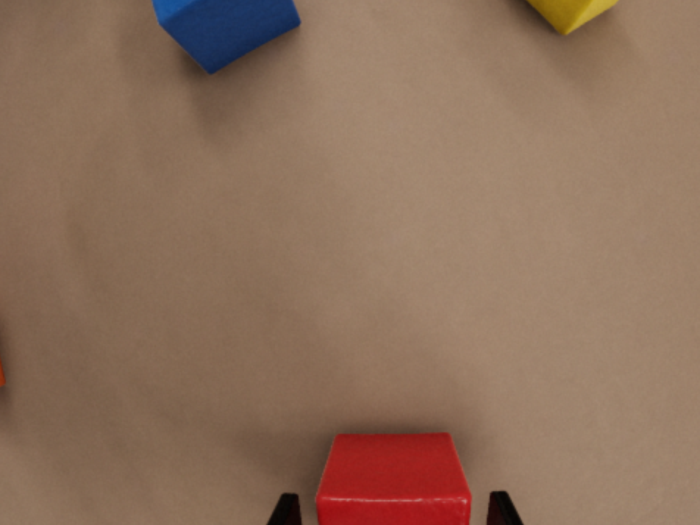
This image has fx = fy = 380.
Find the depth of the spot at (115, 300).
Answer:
16.1 cm
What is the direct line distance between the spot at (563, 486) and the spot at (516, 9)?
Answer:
23.0 cm
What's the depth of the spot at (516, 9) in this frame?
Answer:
13.9 cm
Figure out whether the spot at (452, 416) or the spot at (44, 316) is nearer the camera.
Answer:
The spot at (452, 416)
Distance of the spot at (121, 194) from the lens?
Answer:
16.0 cm
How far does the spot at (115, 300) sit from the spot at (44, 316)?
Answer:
6.2 cm
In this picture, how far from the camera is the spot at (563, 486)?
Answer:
13.9 cm
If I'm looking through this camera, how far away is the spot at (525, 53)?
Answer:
13.9 cm
